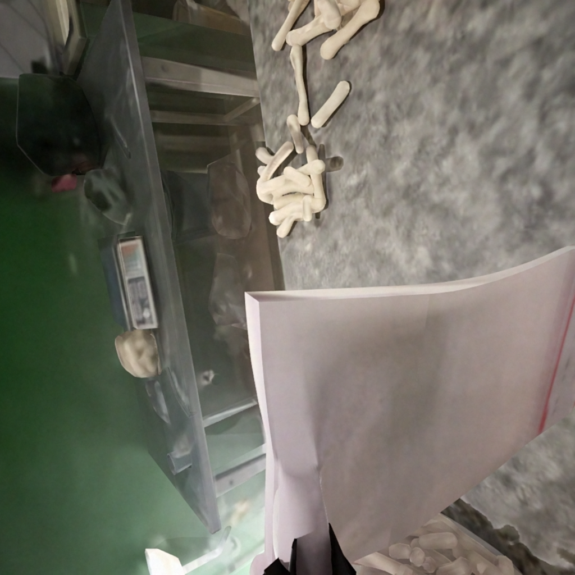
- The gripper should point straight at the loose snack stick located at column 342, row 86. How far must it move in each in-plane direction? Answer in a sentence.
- Getting the TCP in line with the loose snack stick located at column 342, row 86 takes 5.1 cm to the right and 19.8 cm up.
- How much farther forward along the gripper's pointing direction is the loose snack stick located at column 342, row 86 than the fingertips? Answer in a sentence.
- The axial distance from the jaws to the loose snack stick located at column 342, row 86 is 32.7 cm.
